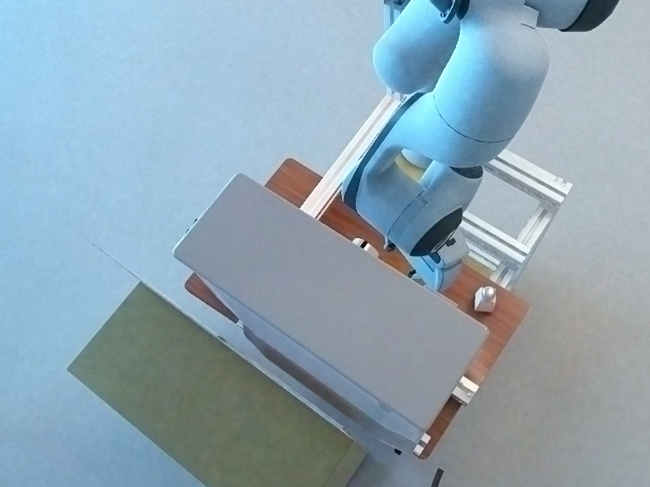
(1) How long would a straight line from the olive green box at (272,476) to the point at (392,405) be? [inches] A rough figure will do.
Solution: 27 inches
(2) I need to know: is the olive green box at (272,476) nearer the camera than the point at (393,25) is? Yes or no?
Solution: no
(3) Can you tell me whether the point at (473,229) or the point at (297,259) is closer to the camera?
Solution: the point at (297,259)
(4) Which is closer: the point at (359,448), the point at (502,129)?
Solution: the point at (502,129)
